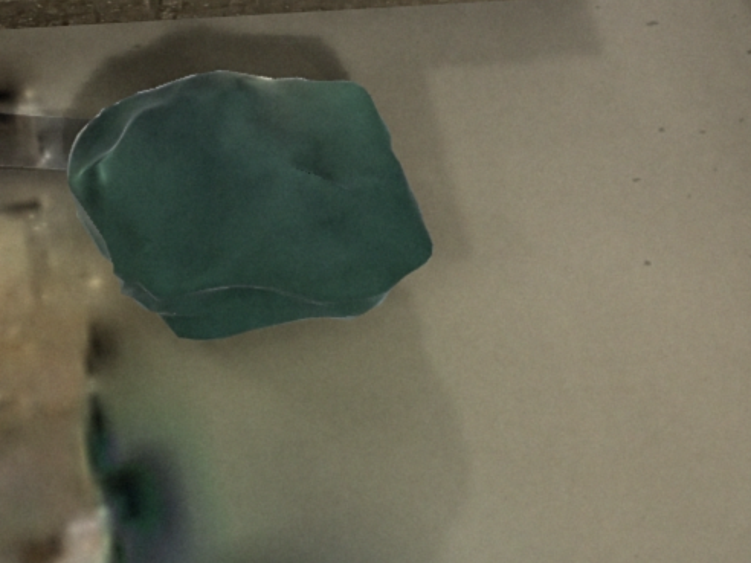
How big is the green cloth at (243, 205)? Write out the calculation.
Actual size ≈ 13.1 cm
Edge pixels: (99, 253), (396, 156)
Size in the image = sqrt((396 - 99)^2 + (253 - 156)^2) = 312 px
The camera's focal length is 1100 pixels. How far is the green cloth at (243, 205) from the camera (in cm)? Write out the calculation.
Depth = focal length * actual size / size in the image = 1100 * 13.1 / 312 = 46.2 cm
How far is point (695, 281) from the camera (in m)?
0.572
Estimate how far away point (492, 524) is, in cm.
49.7
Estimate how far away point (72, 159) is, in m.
0.454
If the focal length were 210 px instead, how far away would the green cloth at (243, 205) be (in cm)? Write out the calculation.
Depth = focal length * actual size / size in the image = 210 * 13.1 / 312 = 8.8 cm
